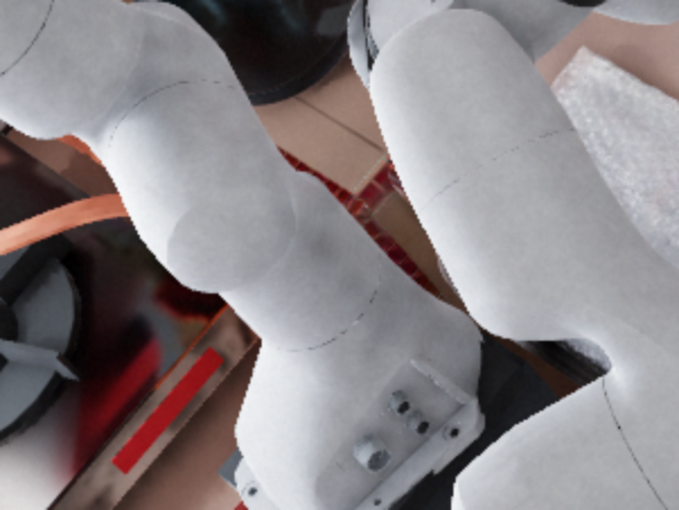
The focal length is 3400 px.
### How far off is the spot at x=673, y=294 from whoever took this picture? Measure in feet.
6.6 feet

### Am I right that the spot at x=104, y=53 is closer to the camera than the spot at x=332, y=95, or not? Answer yes or no.
Yes

### At what distance from the camera does the spot at x=116, y=136 appear? Measure in feet.
7.7 feet

### Give me the depth of the spot at x=481, y=371. Measure in feet.
8.5 feet

### Answer this for the image: the spot at x=465, y=5 closer to the camera than the spot at x=25, y=328? Answer yes or no.
Yes

